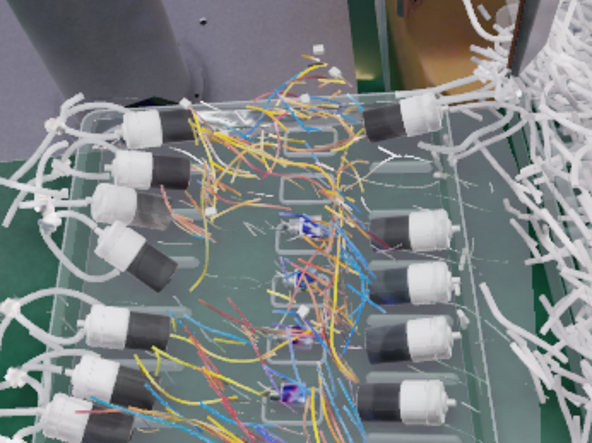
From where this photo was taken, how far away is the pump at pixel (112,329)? approx. 24 inches
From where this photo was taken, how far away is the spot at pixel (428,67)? approx. 49 inches
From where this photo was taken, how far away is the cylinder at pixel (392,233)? approx. 25 inches
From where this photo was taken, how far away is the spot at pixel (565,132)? approx. 21 inches
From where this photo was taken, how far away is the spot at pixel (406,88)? approx. 50 inches
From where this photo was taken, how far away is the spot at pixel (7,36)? approx. 51 inches
